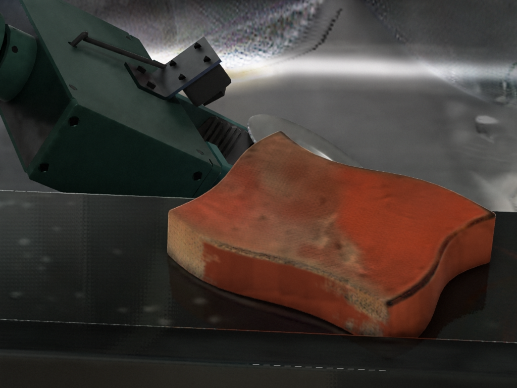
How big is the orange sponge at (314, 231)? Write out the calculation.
Real size ≈ 10.7 cm
Endpoints: (203, 193), (451, 279)
Apparent size = √((451 − 203)² + (279 − 193)²) = 262 px
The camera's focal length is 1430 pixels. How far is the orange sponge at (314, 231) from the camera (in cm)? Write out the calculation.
Depth = focal length × real size / apparent size = 1430 × 10.7 / 262 = 58.4 cm
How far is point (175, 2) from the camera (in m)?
0.944
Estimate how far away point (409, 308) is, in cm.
53.7
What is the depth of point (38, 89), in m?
0.691
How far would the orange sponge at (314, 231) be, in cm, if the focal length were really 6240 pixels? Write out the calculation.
Depth = focal length × real size / apparent size = 6240 × 10.7 / 262 = 254.8 cm
